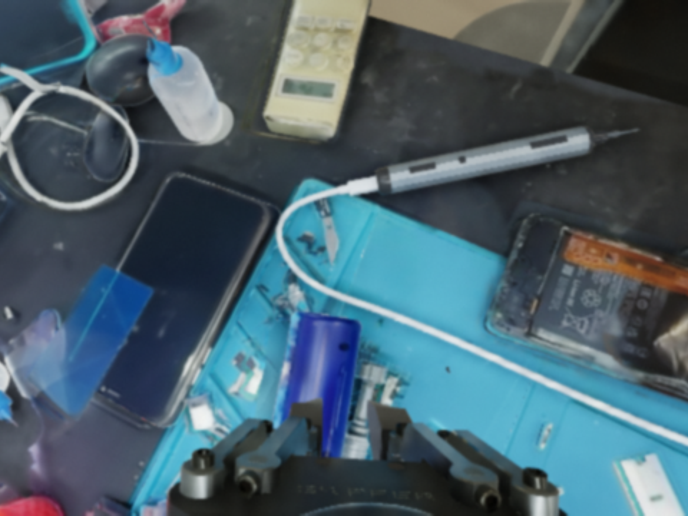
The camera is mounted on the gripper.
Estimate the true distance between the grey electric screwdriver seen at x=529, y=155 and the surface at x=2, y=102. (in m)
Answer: ~0.360 m.
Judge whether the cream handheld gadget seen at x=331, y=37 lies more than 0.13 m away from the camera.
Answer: Yes.
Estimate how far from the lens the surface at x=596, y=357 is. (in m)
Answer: ~0.267 m.
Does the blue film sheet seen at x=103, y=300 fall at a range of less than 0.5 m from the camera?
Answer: Yes.
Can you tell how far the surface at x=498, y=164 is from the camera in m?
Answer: ~0.294 m.
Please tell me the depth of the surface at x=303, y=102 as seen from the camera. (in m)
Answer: ~0.308 m.
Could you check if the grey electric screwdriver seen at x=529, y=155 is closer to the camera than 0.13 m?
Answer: No.
